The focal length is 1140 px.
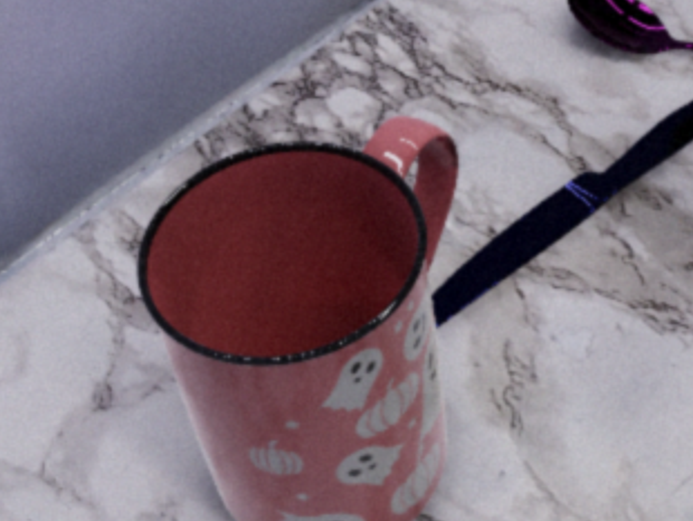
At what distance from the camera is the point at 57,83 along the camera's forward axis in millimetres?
554

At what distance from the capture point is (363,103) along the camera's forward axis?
0.560 m

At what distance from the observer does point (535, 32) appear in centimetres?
58.0

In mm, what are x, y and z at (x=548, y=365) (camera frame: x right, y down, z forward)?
(79, 40, 448)

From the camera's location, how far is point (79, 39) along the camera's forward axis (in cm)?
55.0

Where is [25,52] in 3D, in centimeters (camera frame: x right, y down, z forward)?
(-15.1, -9.8, 53.1)

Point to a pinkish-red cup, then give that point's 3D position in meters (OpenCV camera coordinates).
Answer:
(327, 363), at (-0.005, 0.028, 0.322)

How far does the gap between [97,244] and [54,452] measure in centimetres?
10.7

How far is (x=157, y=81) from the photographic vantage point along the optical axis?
602mm

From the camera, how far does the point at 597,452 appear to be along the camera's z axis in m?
0.422

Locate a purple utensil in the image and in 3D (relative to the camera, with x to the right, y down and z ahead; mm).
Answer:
[615,23], at (137, -120, 569)

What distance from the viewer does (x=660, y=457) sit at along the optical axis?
0.417m

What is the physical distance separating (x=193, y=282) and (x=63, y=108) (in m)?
0.214

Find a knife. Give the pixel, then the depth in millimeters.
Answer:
[519,249], 484 millimeters

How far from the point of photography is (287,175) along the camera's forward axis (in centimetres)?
38.0
